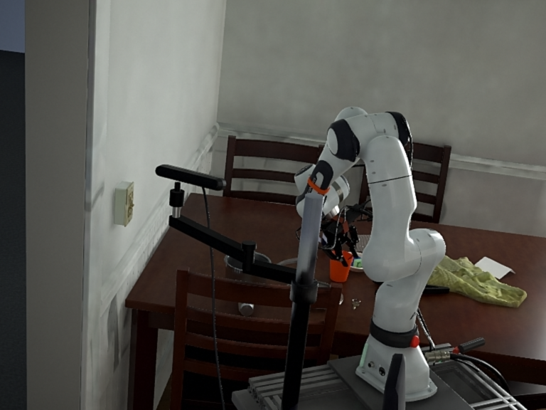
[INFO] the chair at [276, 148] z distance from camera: 3.54 metres.
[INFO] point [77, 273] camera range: 2.01 metres.
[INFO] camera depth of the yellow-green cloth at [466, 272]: 2.86 metres.
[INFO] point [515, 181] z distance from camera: 3.81 metres.
